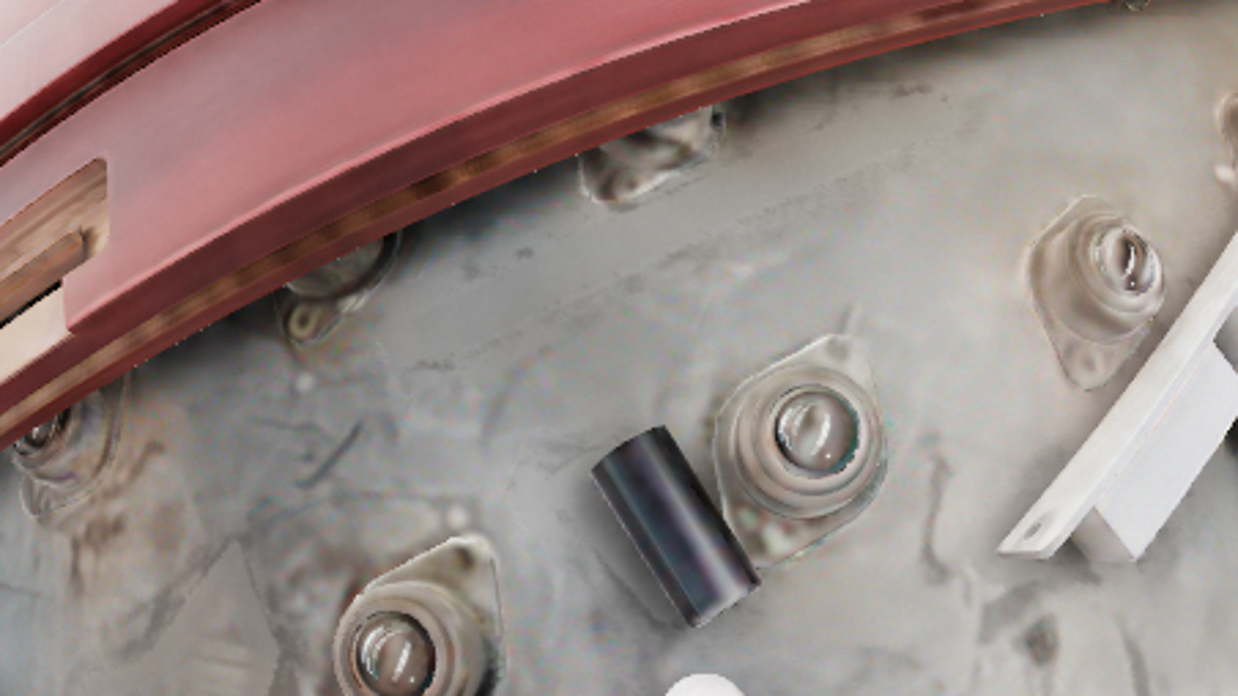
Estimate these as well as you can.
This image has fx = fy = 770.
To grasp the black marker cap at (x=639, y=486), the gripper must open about 15 millimeters.
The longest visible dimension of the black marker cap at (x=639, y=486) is 31 millimeters.
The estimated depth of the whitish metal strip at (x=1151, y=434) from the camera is 122 millimeters.
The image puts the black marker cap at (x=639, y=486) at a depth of 123 millimeters.
